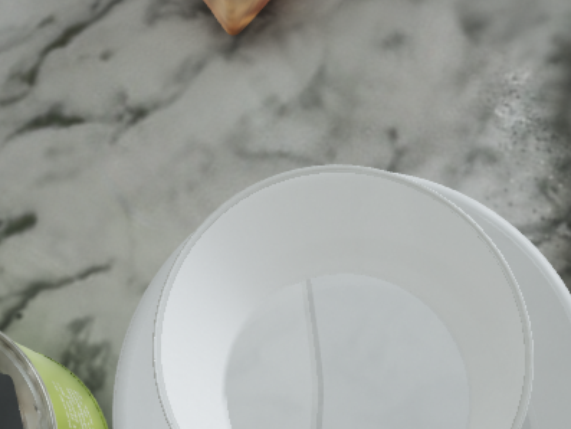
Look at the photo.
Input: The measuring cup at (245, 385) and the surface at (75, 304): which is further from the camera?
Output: The surface at (75, 304).
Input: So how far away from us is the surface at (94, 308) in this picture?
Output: 304 mm.
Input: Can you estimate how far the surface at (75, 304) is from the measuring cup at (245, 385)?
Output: 164 mm.
